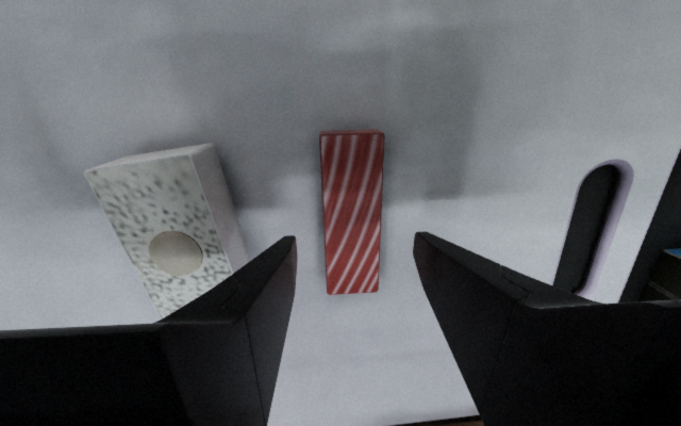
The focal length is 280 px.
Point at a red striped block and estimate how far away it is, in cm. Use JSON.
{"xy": [356, 202], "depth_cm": 11.7}
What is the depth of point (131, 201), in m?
0.10
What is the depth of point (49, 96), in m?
0.10
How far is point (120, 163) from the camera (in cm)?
9.5
